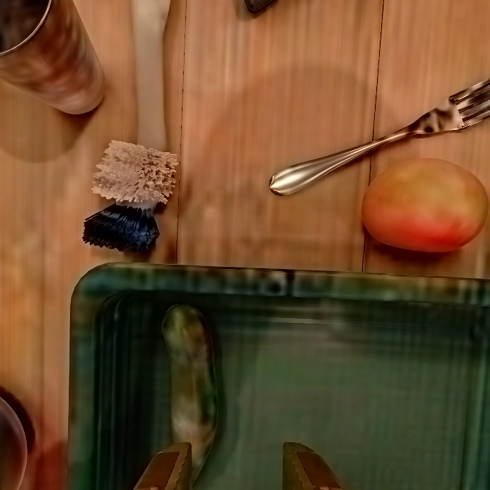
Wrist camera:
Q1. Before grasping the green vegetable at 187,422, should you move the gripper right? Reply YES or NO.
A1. NO

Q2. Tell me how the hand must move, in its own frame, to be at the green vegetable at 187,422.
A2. left 3.4 cm, down 1.9 cm, forward 7.5 cm

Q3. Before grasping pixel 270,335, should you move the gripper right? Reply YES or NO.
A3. YES

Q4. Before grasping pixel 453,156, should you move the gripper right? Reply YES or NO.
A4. YES

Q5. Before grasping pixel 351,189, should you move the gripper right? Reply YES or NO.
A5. YES

